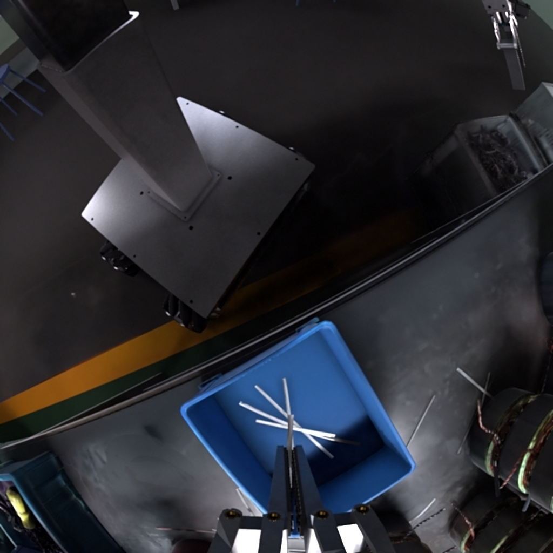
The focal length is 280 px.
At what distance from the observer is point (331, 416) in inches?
10.26

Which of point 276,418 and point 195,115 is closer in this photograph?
point 276,418

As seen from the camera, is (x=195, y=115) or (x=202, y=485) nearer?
(x=202, y=485)

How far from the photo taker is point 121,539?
0.23 metres

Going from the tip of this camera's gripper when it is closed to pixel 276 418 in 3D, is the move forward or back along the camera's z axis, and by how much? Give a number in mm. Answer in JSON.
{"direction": "forward", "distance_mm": 88}

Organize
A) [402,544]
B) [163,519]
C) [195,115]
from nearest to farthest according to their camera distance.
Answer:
[402,544], [163,519], [195,115]

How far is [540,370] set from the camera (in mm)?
265

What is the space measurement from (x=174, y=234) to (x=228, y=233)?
0.535 feet

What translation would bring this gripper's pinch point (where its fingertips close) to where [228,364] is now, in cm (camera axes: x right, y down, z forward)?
(-5.8, -3.9, 10.6)

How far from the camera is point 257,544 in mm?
80

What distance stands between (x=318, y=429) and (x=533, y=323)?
1.132ft

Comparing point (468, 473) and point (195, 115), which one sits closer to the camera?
point (468, 473)

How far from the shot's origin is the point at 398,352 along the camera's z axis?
0.27 m

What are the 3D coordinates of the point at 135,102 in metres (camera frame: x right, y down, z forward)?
(-0.229, -0.282, 0.344)

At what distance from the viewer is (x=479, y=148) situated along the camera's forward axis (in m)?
0.73

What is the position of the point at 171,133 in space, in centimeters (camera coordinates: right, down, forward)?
(-21.3, -28.9, 47.9)

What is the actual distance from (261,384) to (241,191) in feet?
2.04

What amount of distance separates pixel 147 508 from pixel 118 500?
46 mm

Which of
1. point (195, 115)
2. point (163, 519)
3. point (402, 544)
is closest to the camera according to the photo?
point (402, 544)

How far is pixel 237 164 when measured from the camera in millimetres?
781

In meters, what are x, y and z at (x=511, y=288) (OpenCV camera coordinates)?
(0.321, 0.016, 0.280)

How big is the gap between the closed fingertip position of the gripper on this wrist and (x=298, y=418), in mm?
99

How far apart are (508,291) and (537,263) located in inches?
3.57

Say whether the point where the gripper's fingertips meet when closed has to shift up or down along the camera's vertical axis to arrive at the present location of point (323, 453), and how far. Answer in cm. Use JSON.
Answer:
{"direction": "down", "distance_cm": 6.3}

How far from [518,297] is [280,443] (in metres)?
0.36

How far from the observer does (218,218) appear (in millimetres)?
760

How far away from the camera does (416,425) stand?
0.26 m
